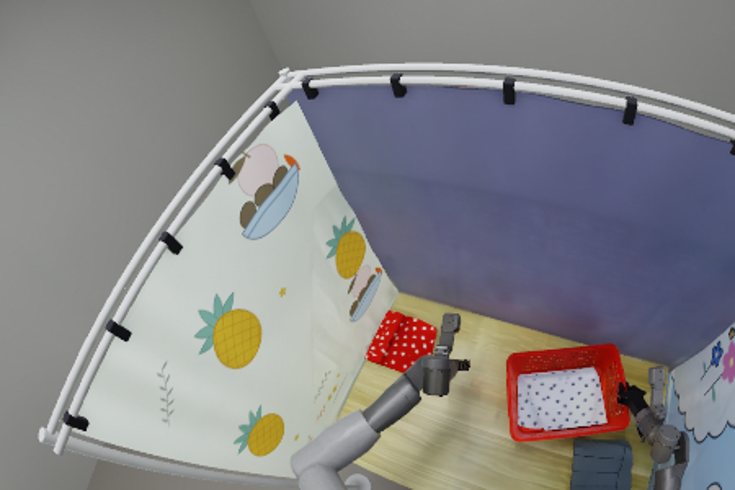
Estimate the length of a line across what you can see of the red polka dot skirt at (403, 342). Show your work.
Real span ~ 18.7 cm
Edges: (392, 368), (415, 318)
Span in pixels = sqrt((415 - 392)**2 + (368 - 318)**2) = 55 px
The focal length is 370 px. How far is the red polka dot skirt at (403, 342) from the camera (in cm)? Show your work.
Distance = focal length * real span / span in pixels = 370 * 18.7 / 55 = 125.8 cm
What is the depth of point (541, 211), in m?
0.688
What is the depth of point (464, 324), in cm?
120.8
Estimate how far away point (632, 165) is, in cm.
49.3
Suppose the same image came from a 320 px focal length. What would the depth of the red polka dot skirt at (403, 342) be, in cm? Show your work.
Distance = focal length * real span / span in pixels = 320 * 18.7 / 55 = 108.8 cm
